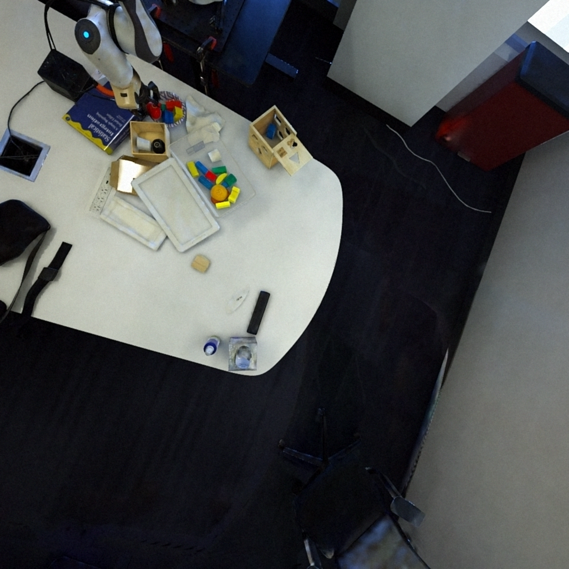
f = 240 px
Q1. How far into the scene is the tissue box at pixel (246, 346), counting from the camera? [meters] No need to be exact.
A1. Approximately 0.96 m.

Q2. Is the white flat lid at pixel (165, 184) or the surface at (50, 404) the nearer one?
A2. The white flat lid at pixel (165, 184).

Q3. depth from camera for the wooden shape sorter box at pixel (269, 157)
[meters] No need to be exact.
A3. Approximately 1.01 m.

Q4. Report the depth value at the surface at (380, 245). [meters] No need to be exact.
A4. Approximately 2.04 m.

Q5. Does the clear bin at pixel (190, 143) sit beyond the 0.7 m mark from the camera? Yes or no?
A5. Yes.

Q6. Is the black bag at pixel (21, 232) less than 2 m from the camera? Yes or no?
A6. Yes.

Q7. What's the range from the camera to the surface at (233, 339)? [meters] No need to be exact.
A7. Approximately 1.03 m.

